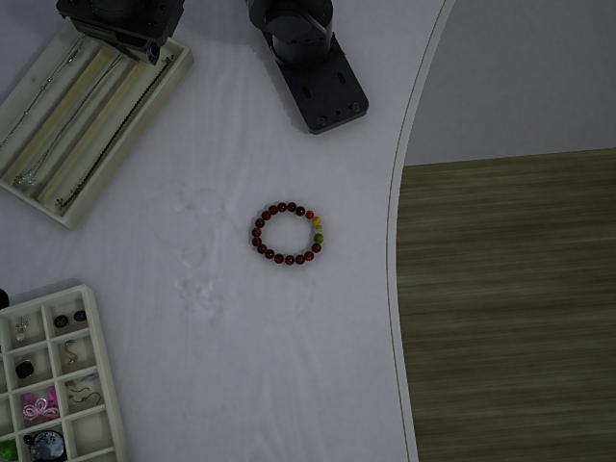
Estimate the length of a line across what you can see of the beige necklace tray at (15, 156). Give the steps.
Real span ~ 13.9 cm
Opposite edges: (29, 69), (134, 145)
Span in the image = sqrt((134 - 29)**2 + (145 - 69)**2) = 130 px
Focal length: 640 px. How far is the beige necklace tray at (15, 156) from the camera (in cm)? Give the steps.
Depth = focal length * real span / span in the image = 640 * 13.9 / 130 = 68.4 cm
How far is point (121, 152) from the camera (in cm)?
66.6
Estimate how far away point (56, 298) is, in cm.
61.5
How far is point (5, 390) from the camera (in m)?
0.609
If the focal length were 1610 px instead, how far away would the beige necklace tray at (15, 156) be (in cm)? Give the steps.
Depth = focal length * real span / span in the image = 1610 * 13.9 / 130 = 172.1 cm
